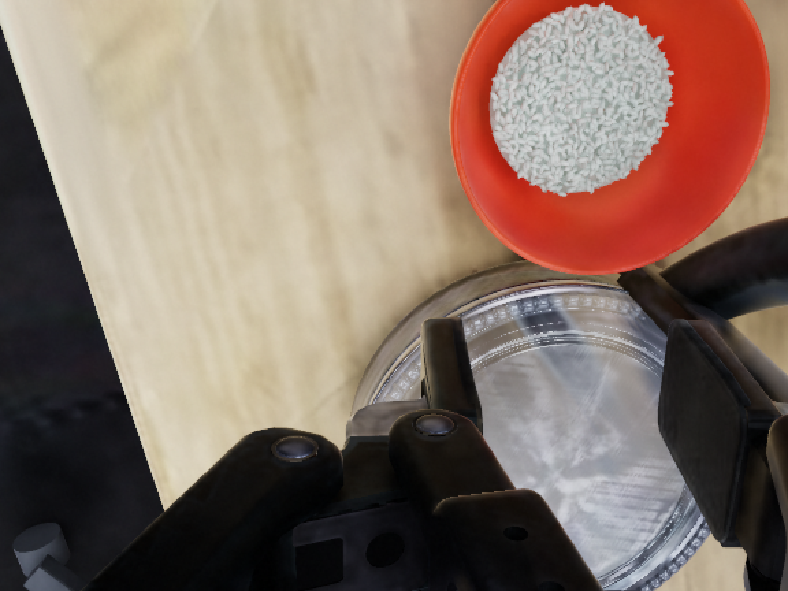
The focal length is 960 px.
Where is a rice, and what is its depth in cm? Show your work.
Location: (569, 64)
Opposite edges: (525, 179), (638, 17)
Size in pixels = √((638 − 525)² + (179 − 17)²) = 198 px
Actual size ≈ 6.8 cm
Depth = focal length × actual size ÷ size in pixels = 960 × 6.8 ÷ 198 = 33.0 cm
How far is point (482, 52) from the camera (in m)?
0.337
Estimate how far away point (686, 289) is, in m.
0.339
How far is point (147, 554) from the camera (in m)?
0.100
